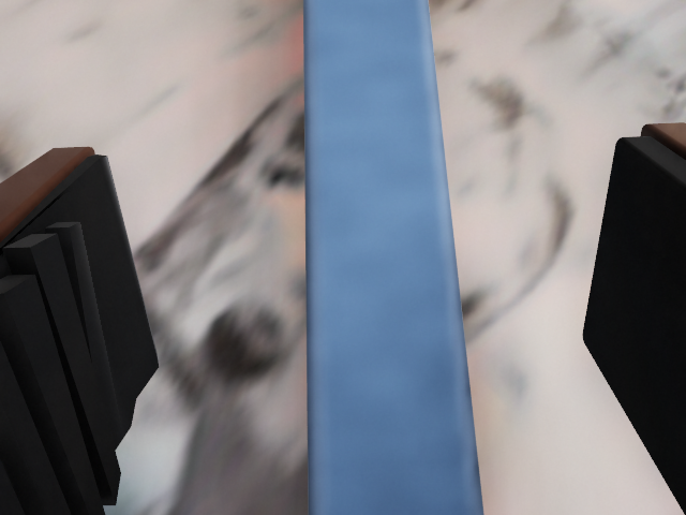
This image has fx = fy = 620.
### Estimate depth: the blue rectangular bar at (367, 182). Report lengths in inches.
2.7

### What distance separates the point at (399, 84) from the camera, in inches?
2.9

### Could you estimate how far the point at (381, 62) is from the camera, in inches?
3.0

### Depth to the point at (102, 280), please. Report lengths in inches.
2.3

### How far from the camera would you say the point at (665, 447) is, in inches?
2.2

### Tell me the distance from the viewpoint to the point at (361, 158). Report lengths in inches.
2.8

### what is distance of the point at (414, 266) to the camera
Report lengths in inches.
2.6

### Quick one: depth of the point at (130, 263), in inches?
2.6

